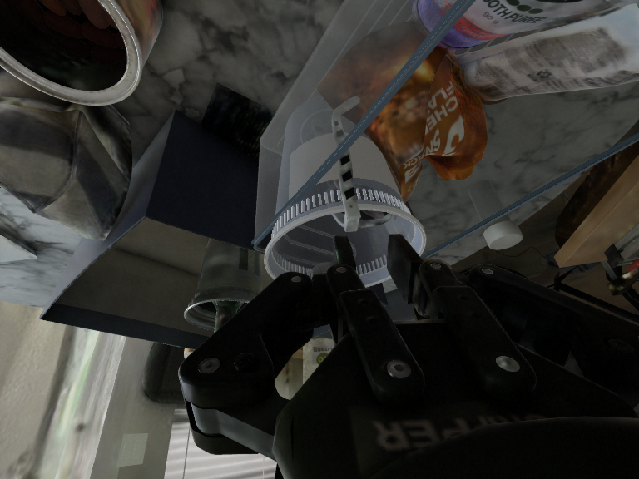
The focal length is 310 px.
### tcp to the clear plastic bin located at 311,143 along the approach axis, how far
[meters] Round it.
0.06 m.

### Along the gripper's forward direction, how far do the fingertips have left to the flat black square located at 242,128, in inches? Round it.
7 in.

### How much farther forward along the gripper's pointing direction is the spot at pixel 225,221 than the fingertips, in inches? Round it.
4 in.

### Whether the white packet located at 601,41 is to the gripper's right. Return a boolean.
True

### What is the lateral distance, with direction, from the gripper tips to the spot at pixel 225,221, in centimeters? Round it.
10 cm left.

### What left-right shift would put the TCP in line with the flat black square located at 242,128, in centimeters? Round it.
9 cm left.

